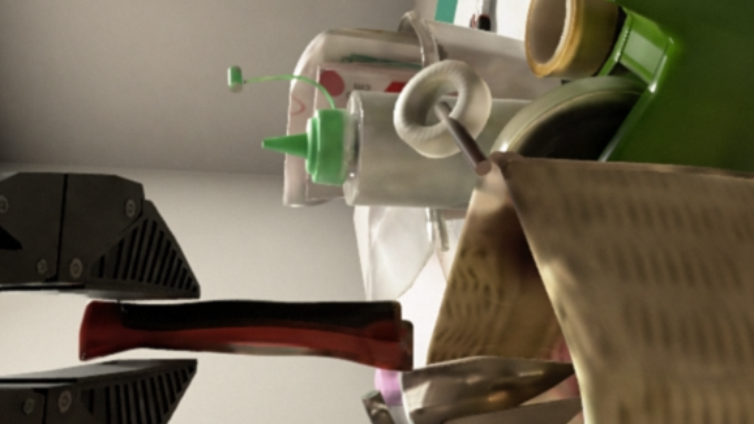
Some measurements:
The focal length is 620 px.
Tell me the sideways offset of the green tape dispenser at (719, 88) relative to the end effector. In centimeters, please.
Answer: Right: 21.2 centimeters
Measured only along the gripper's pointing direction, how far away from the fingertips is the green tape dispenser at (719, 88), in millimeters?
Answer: 65 millimeters
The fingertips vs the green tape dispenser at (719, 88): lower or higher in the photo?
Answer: Lower
